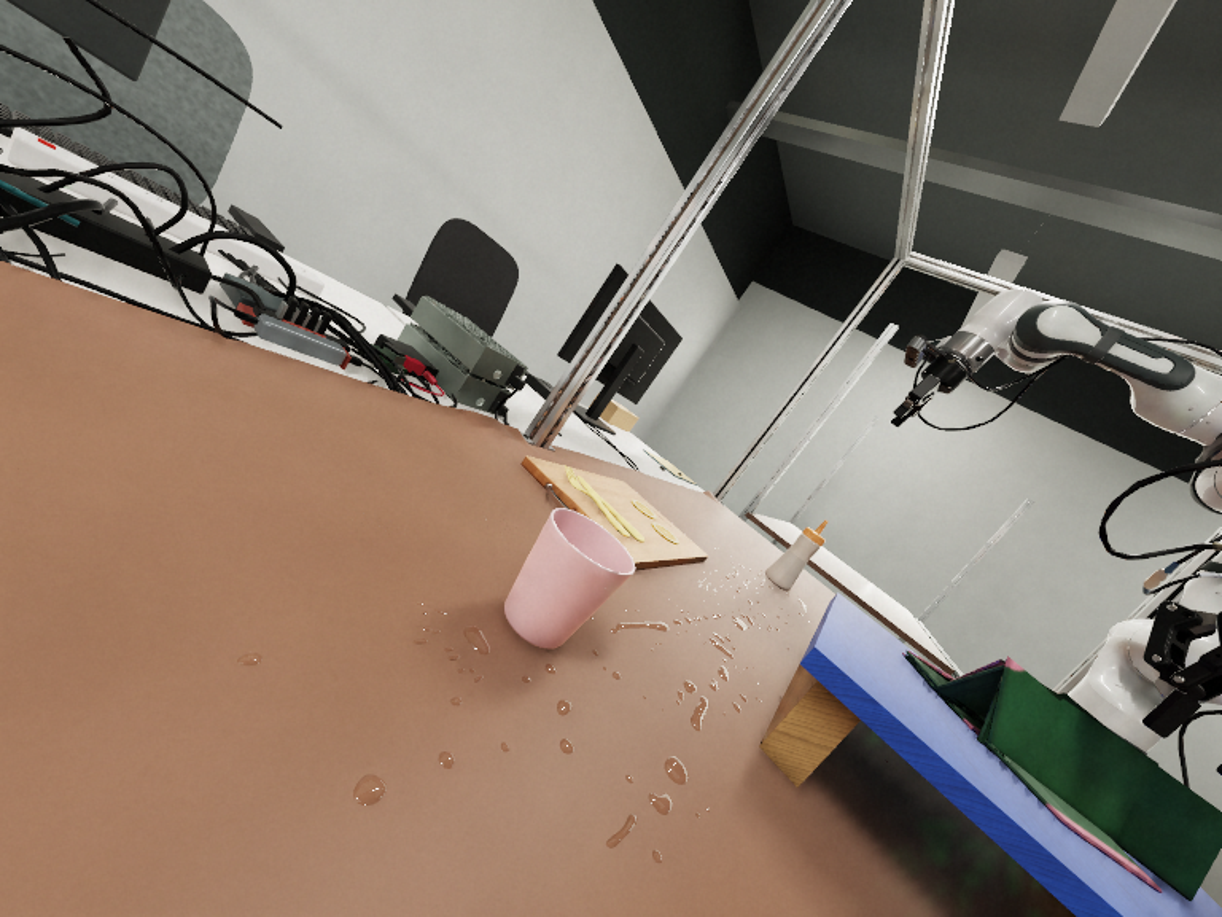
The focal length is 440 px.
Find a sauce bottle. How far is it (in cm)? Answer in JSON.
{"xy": [786, 577], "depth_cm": 107.0}
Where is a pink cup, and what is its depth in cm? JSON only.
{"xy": [570, 589], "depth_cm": 30.7}
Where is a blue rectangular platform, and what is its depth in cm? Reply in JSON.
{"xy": [1081, 876], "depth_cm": 28.4}
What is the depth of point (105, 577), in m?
0.192
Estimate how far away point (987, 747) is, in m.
0.427
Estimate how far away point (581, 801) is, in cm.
24.0
